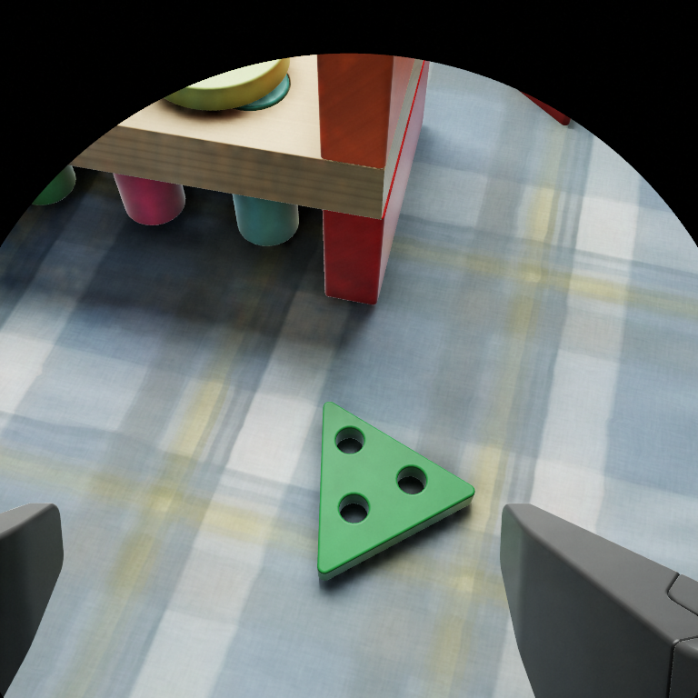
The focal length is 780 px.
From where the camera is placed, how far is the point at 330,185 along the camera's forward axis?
220 millimetres

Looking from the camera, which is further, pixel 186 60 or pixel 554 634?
pixel 554 634

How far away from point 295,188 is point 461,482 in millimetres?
97

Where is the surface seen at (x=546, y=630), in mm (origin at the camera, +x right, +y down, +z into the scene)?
(24, 35, 96)

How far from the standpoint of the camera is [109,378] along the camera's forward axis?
252mm

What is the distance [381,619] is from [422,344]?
0.090 meters

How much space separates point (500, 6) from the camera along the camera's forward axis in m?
0.017

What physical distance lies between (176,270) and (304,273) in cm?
4.5

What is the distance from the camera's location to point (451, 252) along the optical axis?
0.280m

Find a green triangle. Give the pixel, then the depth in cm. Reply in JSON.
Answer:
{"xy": [402, 511], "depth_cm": 22.1}

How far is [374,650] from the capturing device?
0.683ft

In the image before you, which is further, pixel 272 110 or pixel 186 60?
pixel 272 110

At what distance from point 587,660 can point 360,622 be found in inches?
5.35

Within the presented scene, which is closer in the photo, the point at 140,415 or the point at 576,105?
the point at 576,105

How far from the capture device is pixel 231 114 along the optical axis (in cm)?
22.1

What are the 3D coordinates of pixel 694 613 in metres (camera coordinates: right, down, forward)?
(0.033, 0.025, 0.074)

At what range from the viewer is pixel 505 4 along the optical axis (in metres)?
0.017

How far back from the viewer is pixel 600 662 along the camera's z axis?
8.2cm
